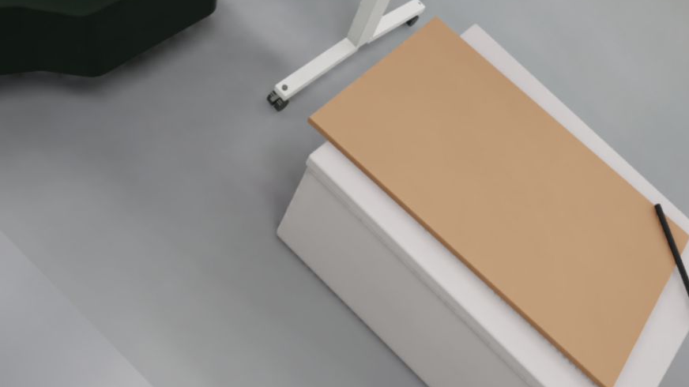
From end to end, how long is the brown board?
a. 371 millimeters
b. 732 millimeters
c. 188 millimeters
d. 1443 millimeters
b
